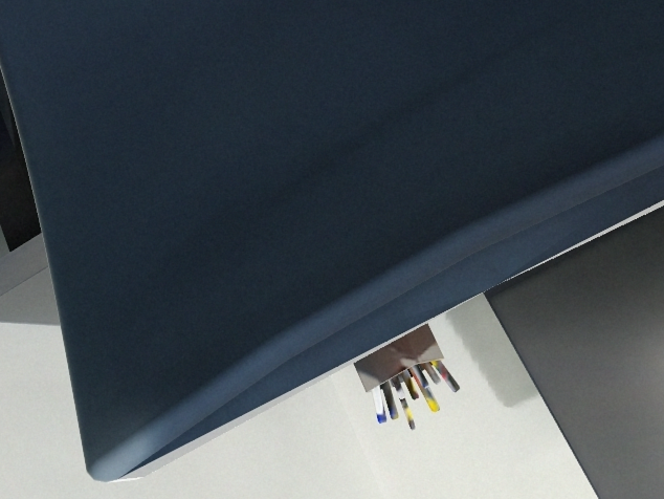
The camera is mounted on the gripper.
I want to know how far the surface at column 113, row 368 is from the camera.
A) 84.8 cm B) 27.7 cm C) 40.2 cm D) 58.4 cm
Answer:
D) 58.4 cm
What's the distance from my viewpoint to the surface at column 408, row 385?
A) 187.7 cm B) 79.7 cm C) 122.3 cm
Answer:
C) 122.3 cm
Distance from the surface at column 86, row 445 to the surface at column 98, row 20?
A) 10.2 cm B) 26.6 cm C) 16.5 cm
Answer:
B) 26.6 cm
please estimate depth for the surface at column 98, row 20
A) 304.8 cm B) 67.9 cm C) 184.8 cm D) 112.0 cm
Answer:
B) 67.9 cm
Depth of the surface at column 368, row 452 from the viewer?
A) 146.5 cm B) 257.7 cm
Answer:
A) 146.5 cm
From the camera, how far is the surface at column 640, row 349?
A) 113.8 cm B) 253.2 cm C) 76.2 cm D) 169.7 cm
Answer:
A) 113.8 cm
